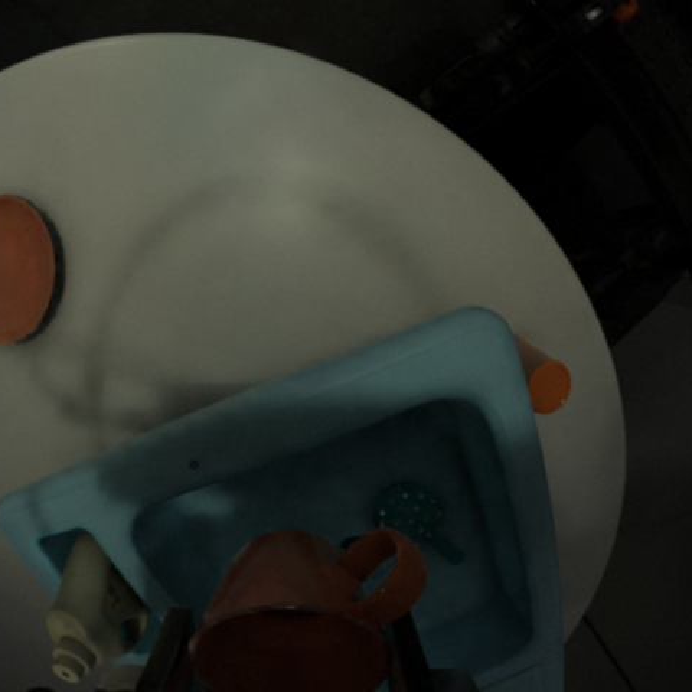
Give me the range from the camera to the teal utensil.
0.223 m.
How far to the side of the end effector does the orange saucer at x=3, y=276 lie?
0.199 m to the left.
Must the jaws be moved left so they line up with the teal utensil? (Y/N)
N.
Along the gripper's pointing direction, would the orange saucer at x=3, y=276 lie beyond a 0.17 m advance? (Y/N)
N.
